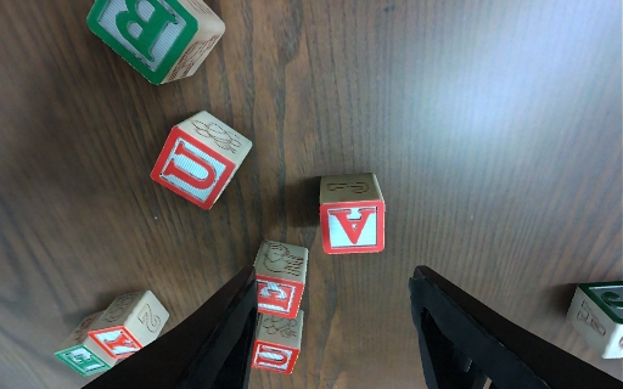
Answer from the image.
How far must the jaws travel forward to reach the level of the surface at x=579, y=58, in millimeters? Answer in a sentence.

Moving straight along its axis, the tool tip reaches the level of the surface at x=579, y=58 after 64 millimeters.

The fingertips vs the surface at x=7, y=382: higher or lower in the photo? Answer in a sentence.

In the photo, the fingertips appear higher than the surface at x=7, y=382.

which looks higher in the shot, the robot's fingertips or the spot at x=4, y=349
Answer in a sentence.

In the shot, the robot's fingertips appear higher than the spot at x=4, y=349.

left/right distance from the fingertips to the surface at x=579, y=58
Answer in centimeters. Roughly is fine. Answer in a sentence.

The side-to-side move that centers the gripper on the surface at x=579, y=58 is 11 centimeters to the right.

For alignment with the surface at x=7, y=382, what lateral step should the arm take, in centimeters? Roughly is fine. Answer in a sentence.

I need to move sideways to line up with the surface at x=7, y=382, and the move is 31 centimeters to the left.

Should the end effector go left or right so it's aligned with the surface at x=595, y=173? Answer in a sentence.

Relative to the end effector, the surface at x=595, y=173 falls on the right.

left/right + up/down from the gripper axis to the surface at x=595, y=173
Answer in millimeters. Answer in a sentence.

Move the gripper 139 millimeters to the right and 12 millimeters up.

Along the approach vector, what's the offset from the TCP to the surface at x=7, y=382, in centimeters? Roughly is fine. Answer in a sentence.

The approach-axis offset between the TCP and the surface at x=7, y=382 is 9 centimeters.

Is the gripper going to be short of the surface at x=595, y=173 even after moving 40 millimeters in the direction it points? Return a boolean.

True

